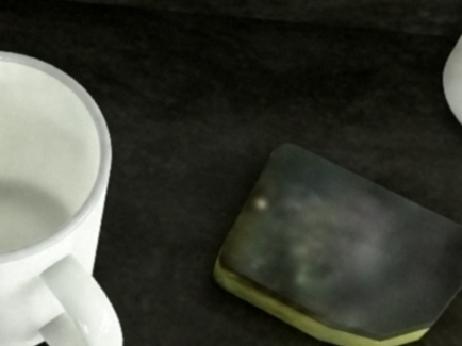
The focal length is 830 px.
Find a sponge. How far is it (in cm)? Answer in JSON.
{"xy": [284, 263], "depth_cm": 32.3}
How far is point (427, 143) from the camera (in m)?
0.388
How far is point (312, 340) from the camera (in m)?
0.328
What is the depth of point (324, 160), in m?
0.352
